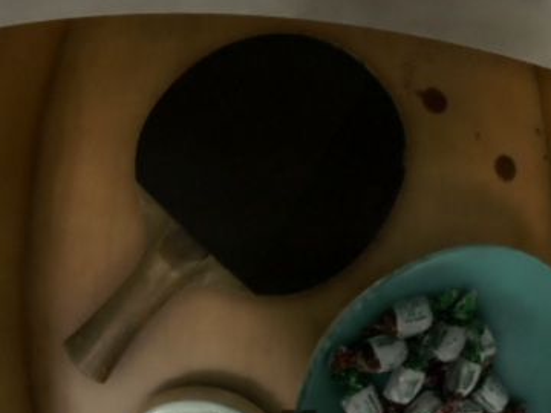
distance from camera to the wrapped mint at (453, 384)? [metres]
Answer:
0.19 metres
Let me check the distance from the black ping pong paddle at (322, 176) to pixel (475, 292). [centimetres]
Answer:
11 centimetres
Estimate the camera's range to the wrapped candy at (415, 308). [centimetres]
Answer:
20 centimetres
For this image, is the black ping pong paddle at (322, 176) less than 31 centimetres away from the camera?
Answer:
yep
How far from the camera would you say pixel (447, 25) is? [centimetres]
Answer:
11 centimetres
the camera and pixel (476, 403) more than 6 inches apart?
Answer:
yep
